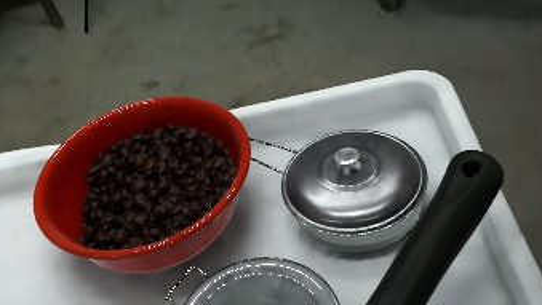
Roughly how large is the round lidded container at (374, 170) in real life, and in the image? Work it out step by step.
Physical size ≈ 9.6 cm
Edge pixels: (281, 181), (423, 181)
Size in pixels = 423 - 281 = 142 px
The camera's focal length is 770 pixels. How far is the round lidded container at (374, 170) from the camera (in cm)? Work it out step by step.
Distance from the camera = focal length × physical size / size in pixels = 770 × 9.6 / 142 = 52.1 cm
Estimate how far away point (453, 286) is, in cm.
47.1
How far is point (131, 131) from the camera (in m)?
0.624
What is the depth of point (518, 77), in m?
1.661
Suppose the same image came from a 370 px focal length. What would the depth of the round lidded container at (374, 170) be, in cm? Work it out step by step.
Distance from the camera = focal length × physical size / size in pixels = 370 × 9.6 / 142 = 25.0 cm
